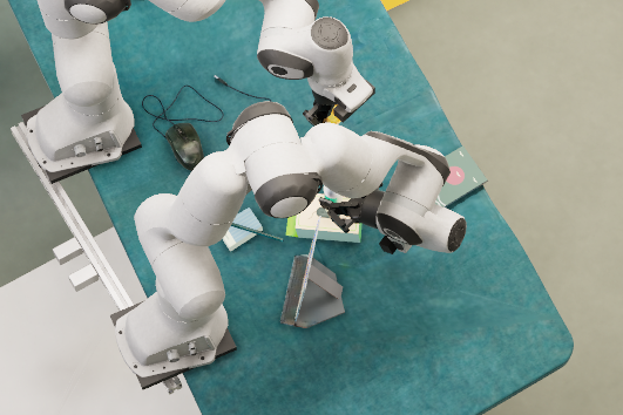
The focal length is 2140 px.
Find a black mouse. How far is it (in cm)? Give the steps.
Pixel: (187, 134)
Endpoints: (173, 152), (200, 139)
Apparent size = sqrt((200 - 173)^2 + (152 - 139)^2) = 30 px
Actual size: about 6.1 cm
Depth = focal length * actual size / apparent size = 2140 * 6.1 / 30 = 435.1 cm
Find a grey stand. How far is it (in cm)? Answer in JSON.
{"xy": [306, 298], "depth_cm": 431.6}
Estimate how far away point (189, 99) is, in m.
4.531
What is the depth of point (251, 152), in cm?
375.4
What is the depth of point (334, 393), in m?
4.230
